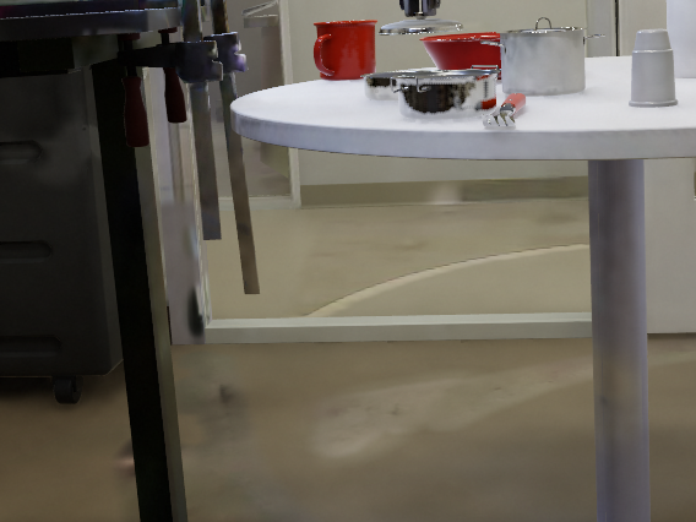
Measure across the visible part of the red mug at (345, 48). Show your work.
Physical size ≈ 8.3 cm
Edges: (345, 20), (345, 80)
Apparent size = 80 - 20 = 60 px
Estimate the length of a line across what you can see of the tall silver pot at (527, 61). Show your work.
Physical size ≈ 6.5 cm
Edges: (542, 33), (545, 95)
Apparent size = √((545 - 542)² + (95 - 33)²) = 62 px
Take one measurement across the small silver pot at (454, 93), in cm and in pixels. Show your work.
Physical size ≈ 9.0 cm
Edges: (398, 100), (496, 88)
Apparent size = √((496 - 398)² + (100 - 88)²) = 99 px
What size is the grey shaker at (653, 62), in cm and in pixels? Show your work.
Physical size ≈ 7.1 cm
Edges: (653, 29), (653, 107)
Apparent size = 107 - 29 = 78 px
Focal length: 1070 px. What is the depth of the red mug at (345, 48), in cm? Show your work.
Distance = focal length × physical size / apparent size = 1070 × 8.3 / 60 = 148.0 cm
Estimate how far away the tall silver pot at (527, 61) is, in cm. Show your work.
Distance = focal length × physical size / apparent size = 1070 × 6.5 / 62 = 112.2 cm
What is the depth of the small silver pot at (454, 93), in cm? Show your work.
Distance = focal length × physical size / apparent size = 1070 × 9.0 / 99 = 97.3 cm
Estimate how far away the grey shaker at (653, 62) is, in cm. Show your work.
Distance = focal length × physical size / apparent size = 1070 × 7.1 / 78 = 97.4 cm
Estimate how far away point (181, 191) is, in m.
2.69
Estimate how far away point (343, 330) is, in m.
2.70
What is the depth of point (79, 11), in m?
1.06
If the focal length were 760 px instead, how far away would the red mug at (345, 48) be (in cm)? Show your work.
Distance = focal length × physical size / apparent size = 760 × 8.3 / 60 = 105.1 cm
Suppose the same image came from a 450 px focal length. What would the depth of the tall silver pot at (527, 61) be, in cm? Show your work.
Distance = focal length × physical size / apparent size = 450 × 6.5 / 62 = 47.2 cm
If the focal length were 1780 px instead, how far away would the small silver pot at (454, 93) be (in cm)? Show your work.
Distance = focal length × physical size / apparent size = 1780 × 9.0 / 99 = 161.8 cm
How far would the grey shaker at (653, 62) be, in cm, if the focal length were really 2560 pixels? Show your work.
Distance = focal length × physical size / apparent size = 2560 × 7.1 / 78 = 233.0 cm
